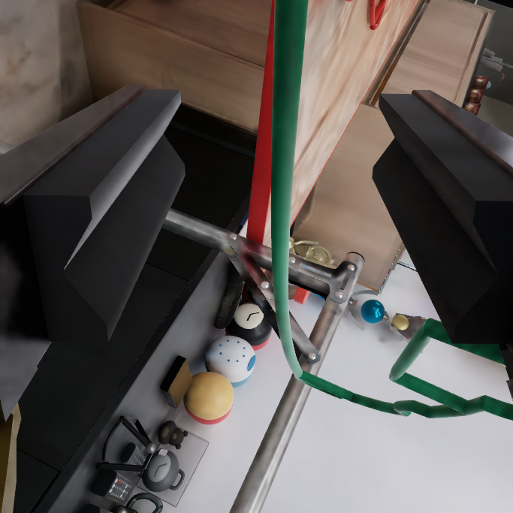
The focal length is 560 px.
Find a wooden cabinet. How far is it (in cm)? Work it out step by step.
Location: (439, 39)
Edge pixels: (408, 42), (467, 64)
Size in pixels = sqrt((467 - 408)**2 + (64 - 42)**2) = 63 px
Physical size ~ 14.9 cm
Depth = focal length * physical size / size in pixels = 560 * 14.9 / 63 = 132.4 cm
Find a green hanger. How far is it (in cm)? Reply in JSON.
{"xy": [285, 31], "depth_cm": 9.1}
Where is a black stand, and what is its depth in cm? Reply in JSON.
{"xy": [141, 435], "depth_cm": 92.9}
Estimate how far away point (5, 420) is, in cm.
6.0
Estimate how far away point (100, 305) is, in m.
0.07
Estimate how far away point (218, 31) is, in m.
1.28
